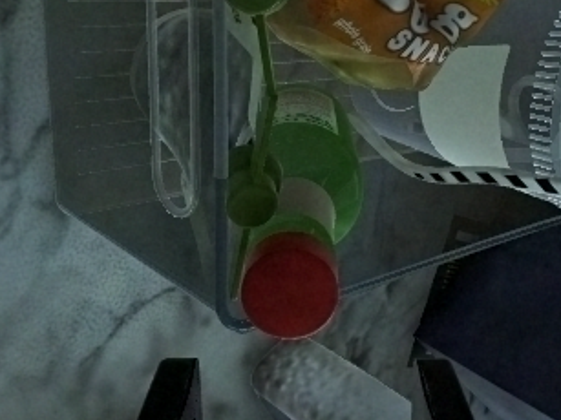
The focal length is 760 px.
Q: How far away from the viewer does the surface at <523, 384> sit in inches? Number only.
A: 16.7
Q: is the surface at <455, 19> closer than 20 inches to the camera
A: yes
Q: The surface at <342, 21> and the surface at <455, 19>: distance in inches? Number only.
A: 1.9
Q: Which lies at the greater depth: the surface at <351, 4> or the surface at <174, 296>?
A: surface at <174, 296>
